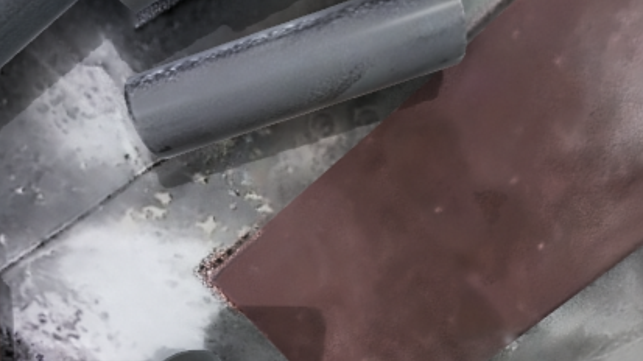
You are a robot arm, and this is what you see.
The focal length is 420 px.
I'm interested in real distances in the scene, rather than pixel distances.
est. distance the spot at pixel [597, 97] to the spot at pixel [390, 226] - 3.2 inches.
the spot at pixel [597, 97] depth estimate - 5.8 inches.
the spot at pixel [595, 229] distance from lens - 6.0 inches.
